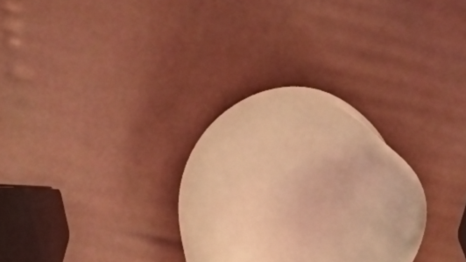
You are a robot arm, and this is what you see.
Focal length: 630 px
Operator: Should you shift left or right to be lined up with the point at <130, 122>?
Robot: left
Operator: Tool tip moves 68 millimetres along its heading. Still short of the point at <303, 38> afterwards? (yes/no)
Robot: No.
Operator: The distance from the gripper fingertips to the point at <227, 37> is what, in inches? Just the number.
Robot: 1.6
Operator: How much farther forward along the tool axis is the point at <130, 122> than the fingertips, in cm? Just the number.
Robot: 2.8
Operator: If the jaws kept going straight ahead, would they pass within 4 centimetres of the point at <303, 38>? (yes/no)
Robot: Yes.
